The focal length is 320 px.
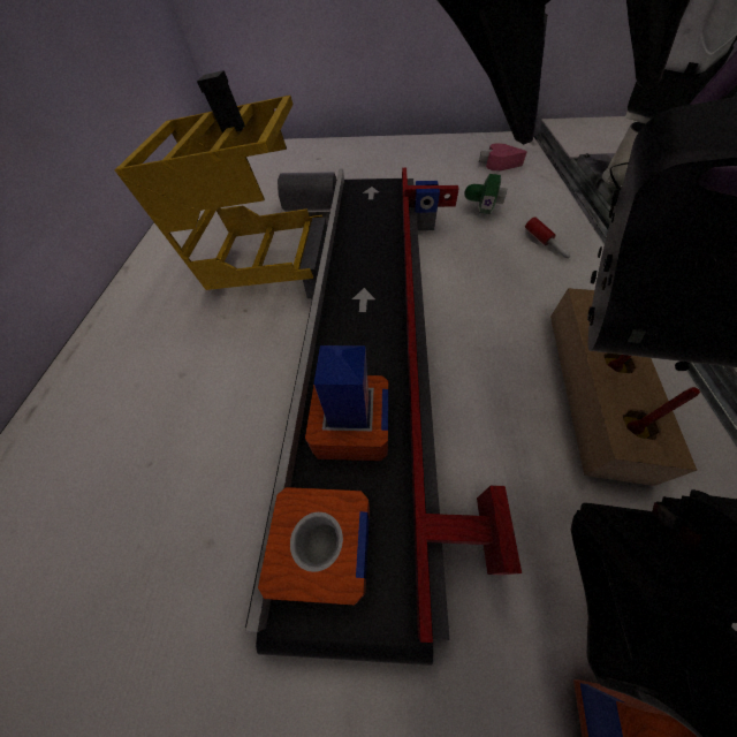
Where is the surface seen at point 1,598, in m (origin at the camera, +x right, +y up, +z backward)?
(-0.277, -0.174, -0.239)

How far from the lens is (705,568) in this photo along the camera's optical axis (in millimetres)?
113

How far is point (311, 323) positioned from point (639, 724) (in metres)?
0.334

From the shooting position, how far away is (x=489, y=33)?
0.573ft

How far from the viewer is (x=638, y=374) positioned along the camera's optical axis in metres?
0.278

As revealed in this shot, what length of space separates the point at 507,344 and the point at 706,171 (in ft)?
0.978

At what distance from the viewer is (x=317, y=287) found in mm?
353

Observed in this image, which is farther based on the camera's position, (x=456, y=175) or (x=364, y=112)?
(x=364, y=112)

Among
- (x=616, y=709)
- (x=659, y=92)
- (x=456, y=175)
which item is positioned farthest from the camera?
(x=456, y=175)

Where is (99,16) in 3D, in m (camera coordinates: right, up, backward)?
(-0.364, 0.476, -0.427)

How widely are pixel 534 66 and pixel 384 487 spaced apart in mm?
297

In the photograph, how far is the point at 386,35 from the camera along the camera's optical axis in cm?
60.5

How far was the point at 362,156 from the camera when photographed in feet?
2.110

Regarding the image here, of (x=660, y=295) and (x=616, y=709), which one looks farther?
(x=616, y=709)

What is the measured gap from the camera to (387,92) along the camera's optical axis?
0.676m

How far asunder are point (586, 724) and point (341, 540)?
17.4cm

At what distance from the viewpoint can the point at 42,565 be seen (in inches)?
9.84
